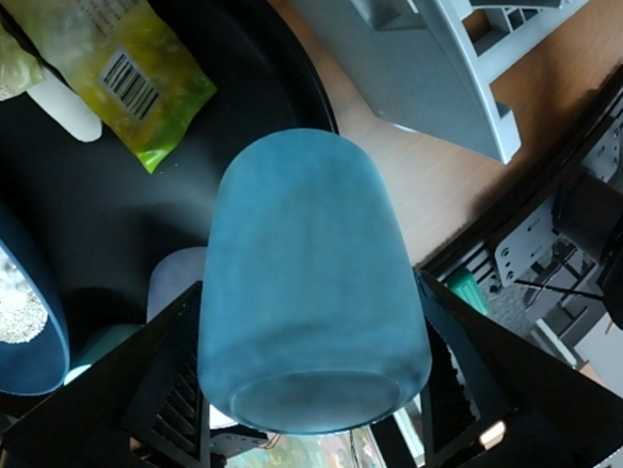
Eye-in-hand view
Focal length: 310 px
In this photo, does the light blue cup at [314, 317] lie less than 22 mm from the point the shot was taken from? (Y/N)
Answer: N
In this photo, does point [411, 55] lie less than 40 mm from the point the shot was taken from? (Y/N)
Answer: N
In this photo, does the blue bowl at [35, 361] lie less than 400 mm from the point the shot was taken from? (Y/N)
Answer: Y
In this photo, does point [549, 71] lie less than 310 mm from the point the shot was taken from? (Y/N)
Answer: Y
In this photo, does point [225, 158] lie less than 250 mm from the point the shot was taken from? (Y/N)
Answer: Y
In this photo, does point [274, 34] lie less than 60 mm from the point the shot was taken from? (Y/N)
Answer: N
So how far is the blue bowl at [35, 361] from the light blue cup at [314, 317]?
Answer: 265 mm
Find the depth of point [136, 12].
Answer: 87 mm
